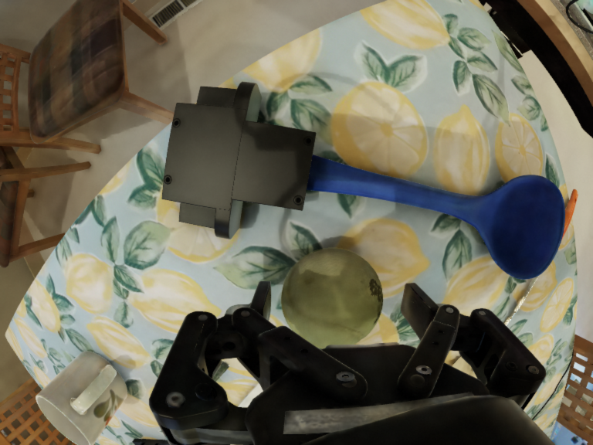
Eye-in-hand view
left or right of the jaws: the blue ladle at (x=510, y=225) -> Right
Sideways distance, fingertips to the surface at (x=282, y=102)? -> 3.7 cm to the left
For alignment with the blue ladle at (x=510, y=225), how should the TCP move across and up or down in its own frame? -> 17.1 cm to the right, then 3.6 cm up
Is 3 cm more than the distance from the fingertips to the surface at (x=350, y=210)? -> No
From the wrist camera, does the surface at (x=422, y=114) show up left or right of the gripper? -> Right
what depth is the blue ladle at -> 18.3 cm
